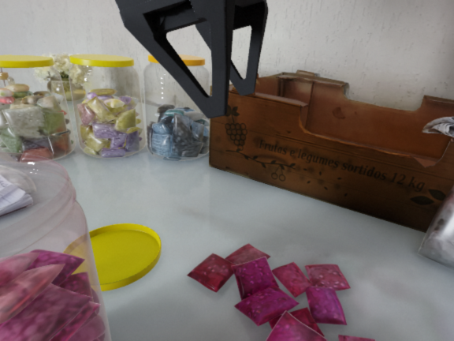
Q1. In the real world, how wide is the red packet near (299, 285)? No need to be exact.
A1. I'd estimate 3 cm.

Q2. What is the real-world size of the red packet near (299, 285) at its longest? No need to be exact.
A2. Roughly 4 cm at its longest.

